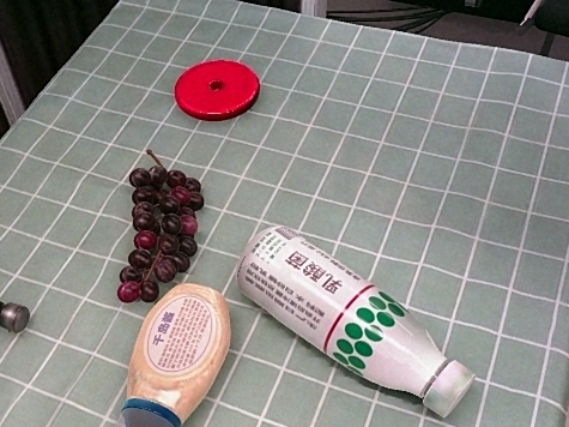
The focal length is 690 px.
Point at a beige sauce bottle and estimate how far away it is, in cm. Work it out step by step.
Location: (170, 368)
Opposite edges: (136, 338), (218, 370)
Apparent size = sqrt((218 - 136)**2 + (370 - 338)**2) = 88 px
Actual size ~ 7.1 cm
Distance from the camera = focal length * actual size / apparent size = 690 * 7.1 / 88 = 55.7 cm
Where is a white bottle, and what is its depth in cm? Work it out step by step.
Location: (288, 258)
Opposite edges: (245, 246), (435, 379)
Apparent size = sqrt((435 - 245)**2 + (379 - 246)**2) = 232 px
Actual size ~ 18.0 cm
Distance from the camera = focal length * actual size / apparent size = 690 * 18.0 / 232 = 53.5 cm
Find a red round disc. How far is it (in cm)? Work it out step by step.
Location: (221, 88)
Opposite edges: (174, 90), (259, 90)
Apparent size = 259 - 174 = 85 px
Actual size ~ 9.5 cm
Distance from the camera = focal length * actual size / apparent size = 690 * 9.5 / 85 = 77.1 cm
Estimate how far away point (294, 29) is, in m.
0.843
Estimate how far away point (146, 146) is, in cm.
74.7
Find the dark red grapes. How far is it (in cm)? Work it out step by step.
Location: (170, 202)
Opposite edges: (133, 225), (196, 232)
Apparent size = sqrt((196 - 133)**2 + (232 - 225)**2) = 63 px
Actual size ~ 5.8 cm
Distance from the camera = focal length * actual size / apparent size = 690 * 5.8 / 63 = 63.5 cm
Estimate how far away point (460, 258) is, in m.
0.623
